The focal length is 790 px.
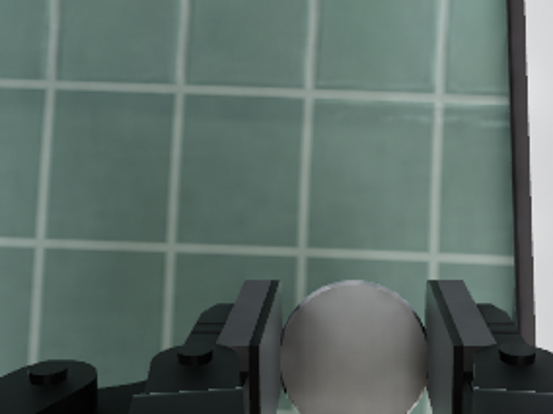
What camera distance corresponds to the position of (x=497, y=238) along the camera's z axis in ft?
0.751

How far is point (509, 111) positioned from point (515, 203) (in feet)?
0.090

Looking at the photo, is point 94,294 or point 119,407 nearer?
point 119,407

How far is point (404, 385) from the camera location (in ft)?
0.497

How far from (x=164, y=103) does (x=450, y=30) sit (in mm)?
88

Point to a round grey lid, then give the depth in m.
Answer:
(335, 372), 0.152 m

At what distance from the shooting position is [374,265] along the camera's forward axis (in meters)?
0.232

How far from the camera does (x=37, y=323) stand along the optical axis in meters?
0.240

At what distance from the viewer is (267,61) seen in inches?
9.23

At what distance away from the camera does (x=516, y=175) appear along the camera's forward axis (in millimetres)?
223

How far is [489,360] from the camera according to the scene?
0.109 m

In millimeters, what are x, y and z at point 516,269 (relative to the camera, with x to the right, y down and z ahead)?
(69, 18, 224)

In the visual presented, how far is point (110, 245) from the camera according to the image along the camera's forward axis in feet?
0.782

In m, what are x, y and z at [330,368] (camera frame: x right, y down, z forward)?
(0.011, 0.031, 0.152)

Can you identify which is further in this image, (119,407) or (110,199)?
(110,199)

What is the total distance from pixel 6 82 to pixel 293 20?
0.087 meters

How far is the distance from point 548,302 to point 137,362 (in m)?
0.120
